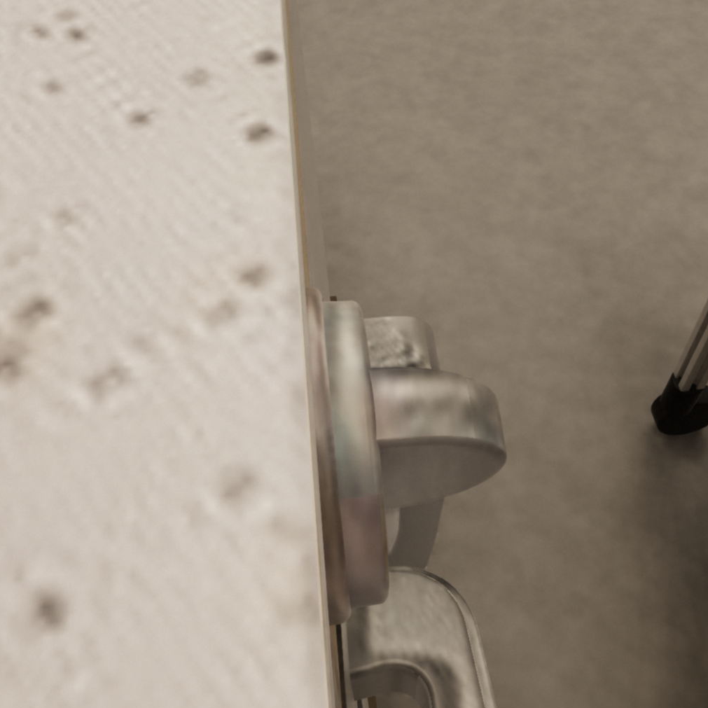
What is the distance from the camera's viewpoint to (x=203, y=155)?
0.338 ft

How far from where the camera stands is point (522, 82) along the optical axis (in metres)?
1.07

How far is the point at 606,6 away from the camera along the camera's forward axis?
1.16 meters

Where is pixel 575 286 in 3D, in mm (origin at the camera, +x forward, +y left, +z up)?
(881, -224, 68)

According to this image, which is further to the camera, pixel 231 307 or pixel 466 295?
pixel 466 295

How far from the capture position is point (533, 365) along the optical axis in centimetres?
82.6

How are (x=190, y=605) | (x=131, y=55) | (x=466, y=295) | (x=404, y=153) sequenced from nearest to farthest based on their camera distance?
(x=190, y=605) < (x=131, y=55) < (x=466, y=295) < (x=404, y=153)

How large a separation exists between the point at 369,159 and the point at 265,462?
0.95 metres

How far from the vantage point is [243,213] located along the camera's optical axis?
0.318 feet

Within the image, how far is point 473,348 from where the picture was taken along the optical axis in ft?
2.76

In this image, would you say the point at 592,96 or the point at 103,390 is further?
the point at 592,96

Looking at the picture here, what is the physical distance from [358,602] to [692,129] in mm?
1005

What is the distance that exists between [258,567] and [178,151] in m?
0.05

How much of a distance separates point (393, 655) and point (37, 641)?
0.452ft

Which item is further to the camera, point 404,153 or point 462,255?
point 404,153

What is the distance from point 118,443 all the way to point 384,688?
14.9 centimetres

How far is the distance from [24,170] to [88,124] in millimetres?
10

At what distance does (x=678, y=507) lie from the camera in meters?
0.74

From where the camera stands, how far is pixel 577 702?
2.122 ft

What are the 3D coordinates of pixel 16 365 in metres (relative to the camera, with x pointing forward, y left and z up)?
(0.086, 0.034, -0.001)

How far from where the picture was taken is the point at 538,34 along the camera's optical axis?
1.13 meters

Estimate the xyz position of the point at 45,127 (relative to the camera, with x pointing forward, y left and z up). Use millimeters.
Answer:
(107, 38, 28)

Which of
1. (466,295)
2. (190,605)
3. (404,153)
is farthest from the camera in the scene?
(404,153)
